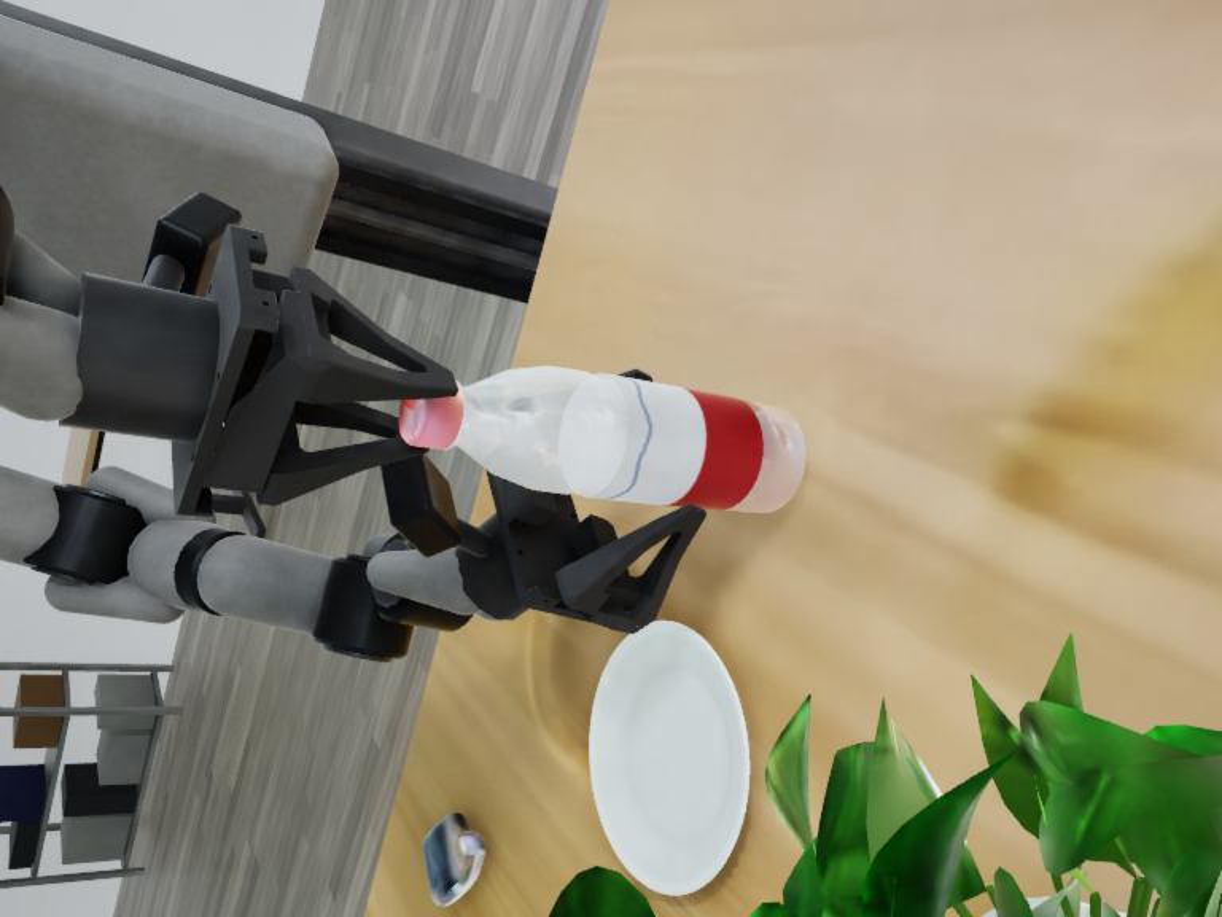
### Pick the nearer of the small rounded gadget located at 451,847 and the water bottle located at 680,441.
the water bottle

### need width of the water bottle located at 680,441
6.1 centimeters

### what depth is the white plate located at 670,764 at
58.3 centimeters

### How far back from the lens is the potted plant located at 1151,803?
18.4 centimeters

